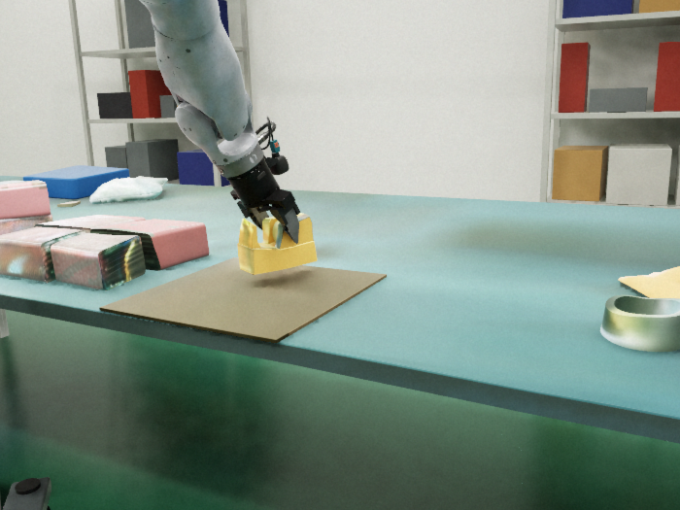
From where the picture was taken, the white bag near column 137, row 189 is about 2.091 m away.
From where the picture was taken, the cardboard sheet near column 291, row 292 is about 1.034 m away.
From where the picture was taken, the wide tape roll near column 659, row 334 is about 0.768 m away.
From where the picture was taken, the yellow tape dispenser near column 262, row 255 is about 1.061 m away.
From where the picture was taken, the point at column 165, row 55 is about 0.829 m away.
